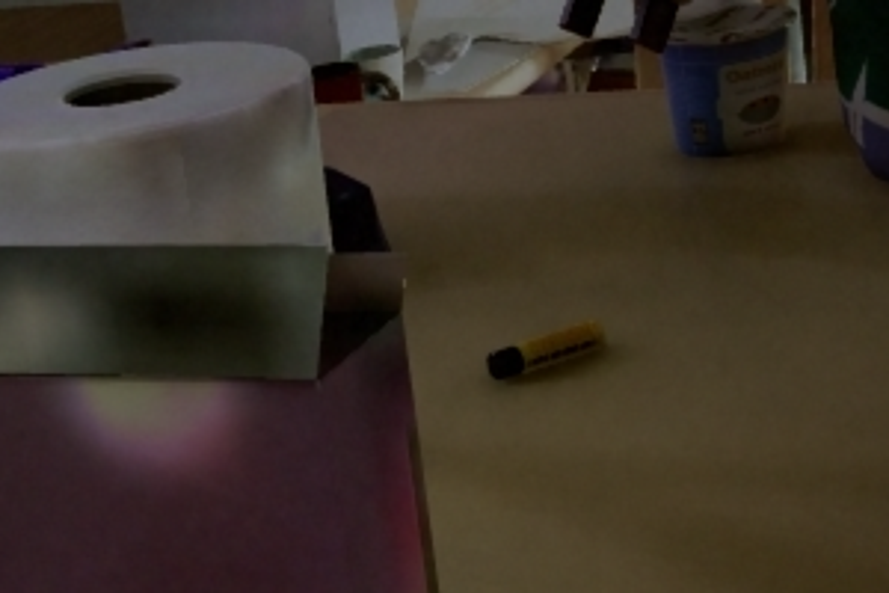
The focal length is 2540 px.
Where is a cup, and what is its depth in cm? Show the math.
Location: (727, 99)
Edges: (664, 80), (784, 80)
Size in the image = 784 − 664 = 120 px
Real size ≈ 7.8 cm
Depth = focal length × real size / size in the image = 2540 × 7.8 / 120 = 165.1 cm
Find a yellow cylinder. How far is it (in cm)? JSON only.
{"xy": [543, 345], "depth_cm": 138.5}
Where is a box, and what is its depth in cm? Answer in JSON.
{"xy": [149, 493], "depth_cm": 65.3}
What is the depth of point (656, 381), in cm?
134.7
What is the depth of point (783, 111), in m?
1.705
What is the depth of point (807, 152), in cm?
168.0
